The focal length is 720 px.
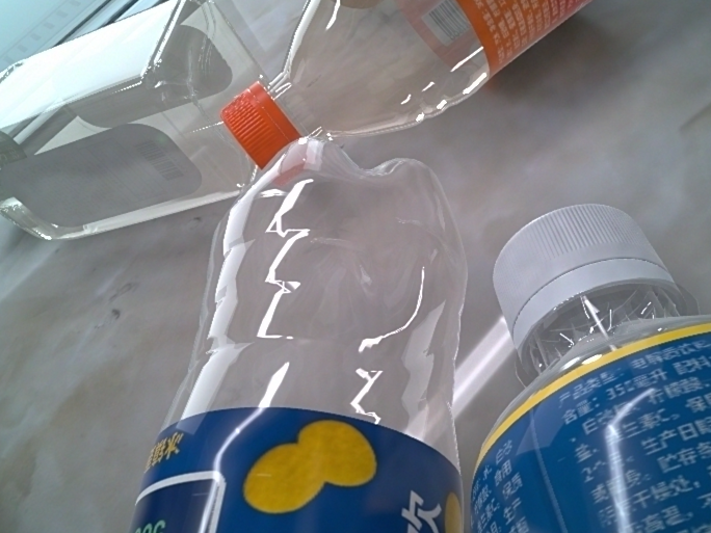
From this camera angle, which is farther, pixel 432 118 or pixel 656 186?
pixel 432 118

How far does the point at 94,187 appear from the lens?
0.823 feet

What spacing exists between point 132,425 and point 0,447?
0.053 metres

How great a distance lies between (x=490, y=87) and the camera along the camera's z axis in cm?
23.1

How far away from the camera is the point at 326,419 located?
0.114m

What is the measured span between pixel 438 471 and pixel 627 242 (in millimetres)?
50

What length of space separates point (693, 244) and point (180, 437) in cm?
12.1

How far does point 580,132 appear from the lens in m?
0.202

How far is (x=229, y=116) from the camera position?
213 mm

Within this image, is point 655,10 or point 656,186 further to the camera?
point 655,10

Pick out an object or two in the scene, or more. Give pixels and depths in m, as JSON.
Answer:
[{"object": "clear plastic bottle", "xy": [122, 129], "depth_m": 0.227}]

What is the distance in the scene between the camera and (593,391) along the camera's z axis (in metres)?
0.089

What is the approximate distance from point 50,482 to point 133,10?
0.290m

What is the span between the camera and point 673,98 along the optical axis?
0.637ft

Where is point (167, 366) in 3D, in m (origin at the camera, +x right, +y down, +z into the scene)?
(-0.057, 0.030, 0.220)

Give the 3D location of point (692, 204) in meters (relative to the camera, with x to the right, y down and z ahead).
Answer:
(0.081, -0.015, 0.172)

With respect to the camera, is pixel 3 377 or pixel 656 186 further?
pixel 3 377

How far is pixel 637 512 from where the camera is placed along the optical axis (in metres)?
0.077
